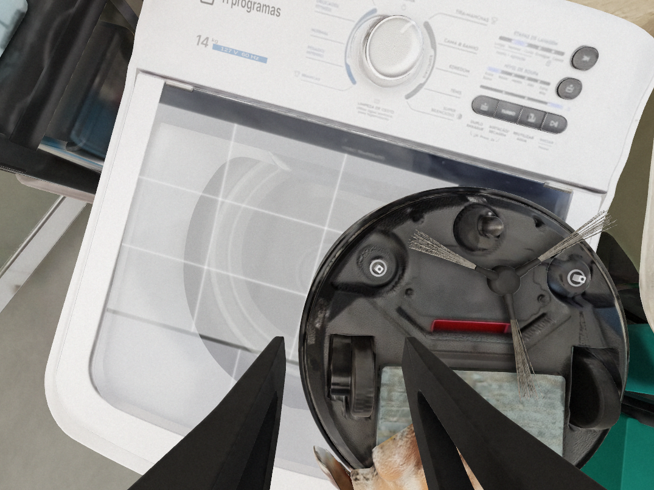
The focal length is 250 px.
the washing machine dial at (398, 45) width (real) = 0.068 m.
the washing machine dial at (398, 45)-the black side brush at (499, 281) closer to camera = The black side brush.
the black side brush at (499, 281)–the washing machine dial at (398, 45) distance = 0.242 m.
